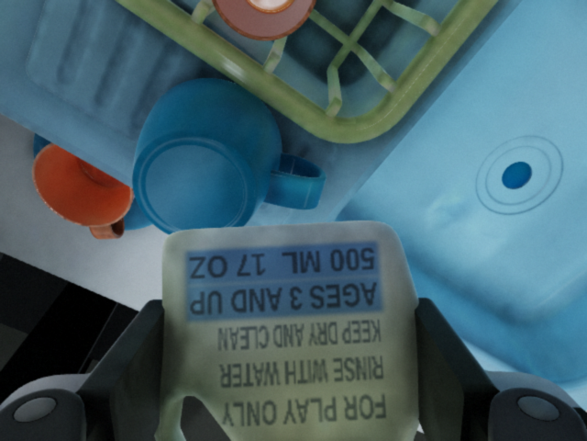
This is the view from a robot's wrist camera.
| depth to the beige toy bottle at (330,322) | 9.0 centimeters |
| the yellow-green drying rack at (175,28) range from camera | 15.4 centimeters |
| nearer item, the blue cup at (202,178) vs the surface at (455,440) | the surface at (455,440) |
| estimated depth of the surface at (1,296) | 105.9 centimeters |
| the surface at (158,162) camera distance | 14.1 centimeters |
| the surface at (509,331) range from camera | 29.8 centimeters |
| sensor-to-surface at (540,190) distance | 26.6 centimeters |
